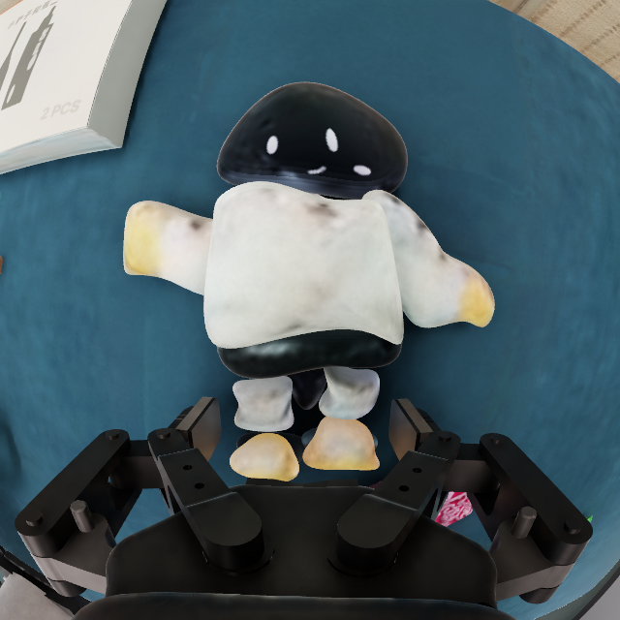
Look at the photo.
### Teleop check: in the wrist view, should I jog up or down to line up with the surface at column 433, row 190, and how far, in centimeters? No need to be exact.
11 centimeters up.

### In the gripper frame, what is the left/right and up/down move toward the surface at column 180, row 55, in centimeters? No need to be exact.
You'd go 8 centimeters to the left and 21 centimeters up.

### What left/right and up/down correction puts the surface at column 159, row 333 dead ahead of the jaws, in centimeters? No need to be exact.
About 8 centimeters to the left and 3 centimeters up.

### Where is the surface at column 433, row 190 left-right relative to the gripper fingers, and how far, in centimeters? No need to be exact.
It comes to 7 centimeters to the right.

